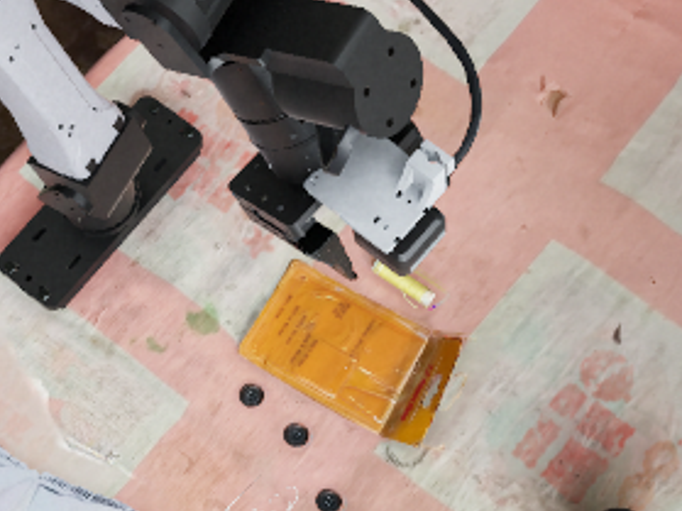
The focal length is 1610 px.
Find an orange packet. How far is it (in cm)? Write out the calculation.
Pixel: (314, 350)
Edge pixels: (264, 309), (442, 397)
Apparent size = √((442 − 264)² + (397 − 309)²) = 199 px
Physical size ≈ 16.4 cm
Depth = focal length × physical size / apparent size = 1610 × 16.4 / 199 = 132.7 cm
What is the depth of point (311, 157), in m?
0.93
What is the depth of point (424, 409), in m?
1.27
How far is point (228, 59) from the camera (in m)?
0.86
